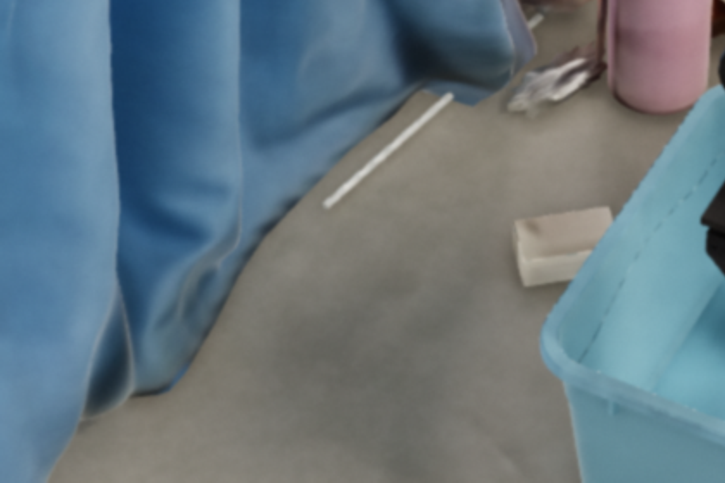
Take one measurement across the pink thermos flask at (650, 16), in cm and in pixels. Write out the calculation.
Real span ≈ 8.8 cm
Opposite edges: (597, 14), (710, 19)
Span in pixels = √((710 - 597)² + (19 - 14)²) = 113 px
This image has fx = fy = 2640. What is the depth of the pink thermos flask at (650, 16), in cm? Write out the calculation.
Distance from the camera = focal length × real span / span in pixels = 2640 × 8.8 / 113 = 205.6 cm
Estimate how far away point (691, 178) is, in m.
1.839
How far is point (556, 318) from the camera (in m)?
1.693
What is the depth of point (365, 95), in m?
2.035
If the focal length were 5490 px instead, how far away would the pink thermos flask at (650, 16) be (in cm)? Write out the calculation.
Distance from the camera = focal length × real span / span in pixels = 5490 × 8.8 / 113 = 427.5 cm
